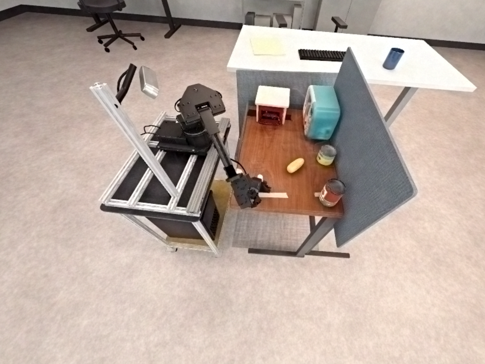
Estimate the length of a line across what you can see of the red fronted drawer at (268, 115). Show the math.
Real size ≈ 11.1 cm
Opposite edges: (258, 114), (282, 117)
Size in the image = sqrt((282 - 258)^2 + (117 - 114)^2) = 24 px
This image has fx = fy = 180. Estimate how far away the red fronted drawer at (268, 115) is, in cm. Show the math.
Distance from the camera = focal length * real size / size in the image = 180 * 11.1 / 24 = 83.2 cm
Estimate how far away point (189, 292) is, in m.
1.04
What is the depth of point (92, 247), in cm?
114.9
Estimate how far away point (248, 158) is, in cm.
74.3
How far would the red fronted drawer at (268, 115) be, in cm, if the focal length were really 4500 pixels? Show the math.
Distance from the camera = focal length * real size / size in the image = 4500 * 11.1 / 24 = 2081.2 cm
